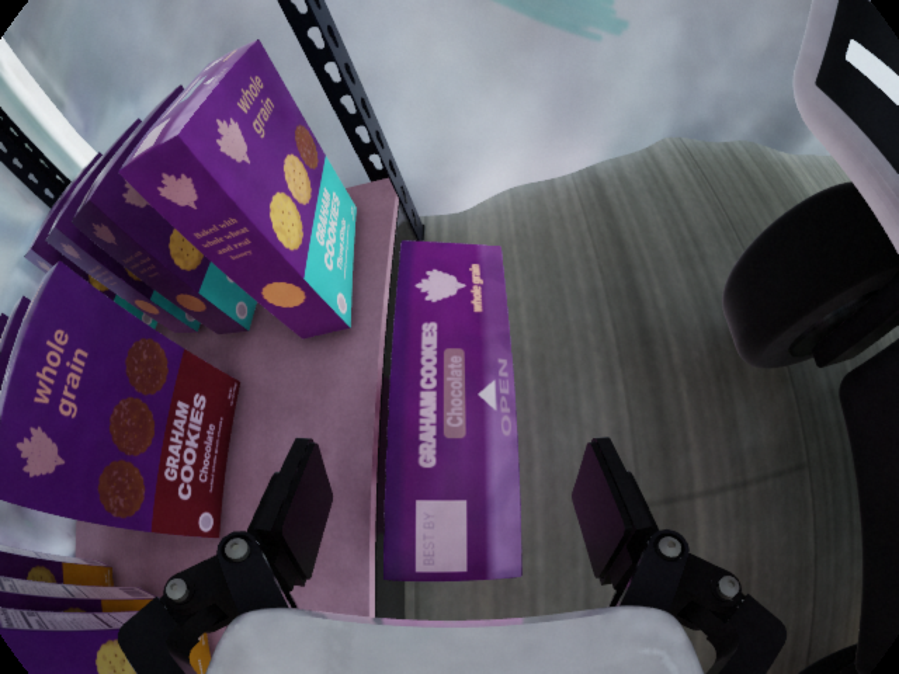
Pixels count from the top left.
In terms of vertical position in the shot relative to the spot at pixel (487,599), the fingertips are further up.
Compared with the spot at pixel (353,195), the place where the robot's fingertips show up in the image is lower.
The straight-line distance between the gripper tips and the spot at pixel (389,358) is 0.165m.
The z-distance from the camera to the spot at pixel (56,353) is 0.123m.
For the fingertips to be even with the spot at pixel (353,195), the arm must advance 0.282m.
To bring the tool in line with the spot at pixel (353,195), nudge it left.
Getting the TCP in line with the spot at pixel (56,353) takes 0.219m left and 0.032m up.
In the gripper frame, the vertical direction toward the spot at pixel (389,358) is down.
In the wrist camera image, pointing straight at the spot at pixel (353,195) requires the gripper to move up.
